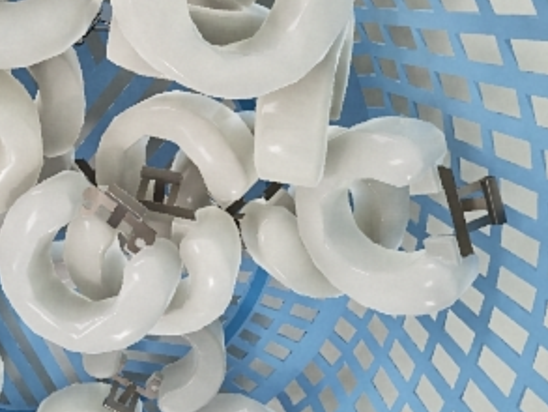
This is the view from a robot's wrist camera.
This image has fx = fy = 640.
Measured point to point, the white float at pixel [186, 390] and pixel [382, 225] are 7 cm apart.
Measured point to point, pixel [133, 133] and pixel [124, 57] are 3 cm apart.
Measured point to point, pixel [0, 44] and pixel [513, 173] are 10 cm apart.
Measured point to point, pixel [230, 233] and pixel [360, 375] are 7 cm apart.
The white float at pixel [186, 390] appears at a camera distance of 19 cm.
